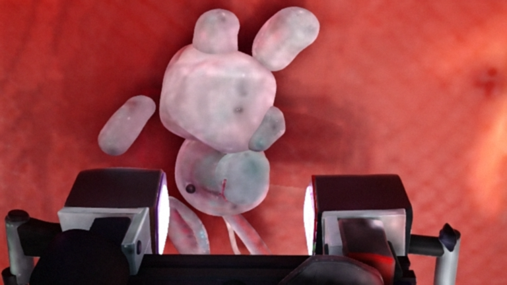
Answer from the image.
Viewed through the wrist-mounted camera, pixel (136, 42) is displaced vertically from the gripper's boresight by 4.4 cm up.
I need to move sideways to line up with pixel (298, 170), and the move is 2.4 cm to the right.
The along-axis distance from the fingertips to pixel (136, 42) works out to 3.4 cm.
Straight-line range from the fingertips to pixel (274, 187): 3.9 cm.
Pixel (136, 42) lies to the gripper's left.
The remaining forward travel before the fingers are even with pixel (298, 170) is 3.3 cm.
